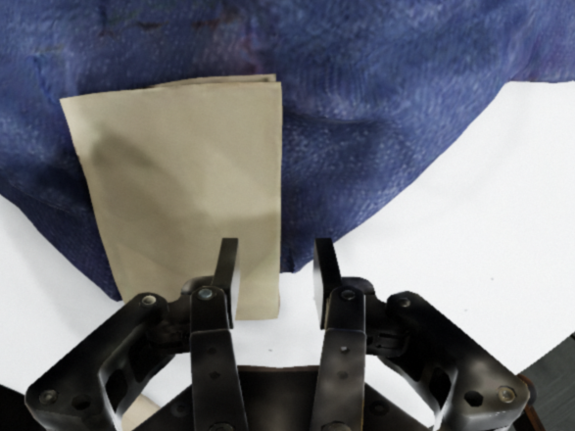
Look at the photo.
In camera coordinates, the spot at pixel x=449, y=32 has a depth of 17.9 cm.
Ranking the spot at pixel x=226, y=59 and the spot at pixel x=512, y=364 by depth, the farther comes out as the spot at pixel x=512, y=364.
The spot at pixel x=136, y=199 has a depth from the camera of 20.1 cm.
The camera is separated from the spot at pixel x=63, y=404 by 8.7 cm.
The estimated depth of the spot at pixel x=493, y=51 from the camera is 18.1 cm.
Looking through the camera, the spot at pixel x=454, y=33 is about 17.9 cm away.
